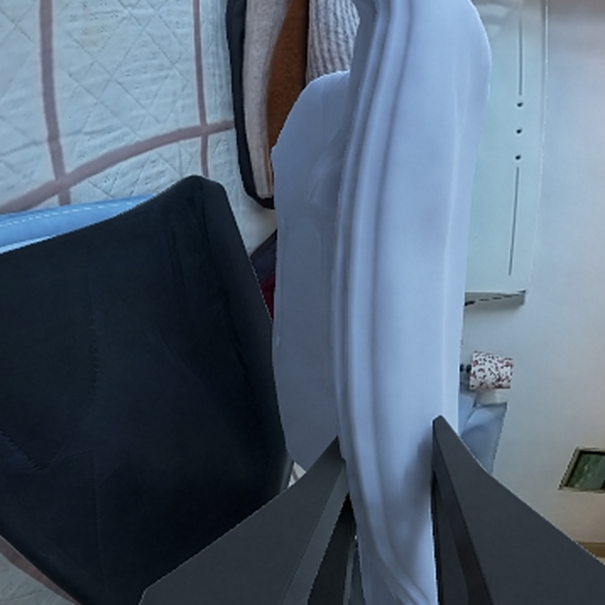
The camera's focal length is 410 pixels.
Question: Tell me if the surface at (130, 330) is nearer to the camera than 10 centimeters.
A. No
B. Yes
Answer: A

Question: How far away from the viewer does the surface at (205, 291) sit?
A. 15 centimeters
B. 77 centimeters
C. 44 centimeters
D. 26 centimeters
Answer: D

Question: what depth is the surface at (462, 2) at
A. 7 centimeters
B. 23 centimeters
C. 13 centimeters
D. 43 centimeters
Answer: A

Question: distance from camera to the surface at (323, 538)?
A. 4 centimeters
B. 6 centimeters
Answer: B

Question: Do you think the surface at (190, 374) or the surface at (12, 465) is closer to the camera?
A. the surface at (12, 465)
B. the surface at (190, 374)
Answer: A

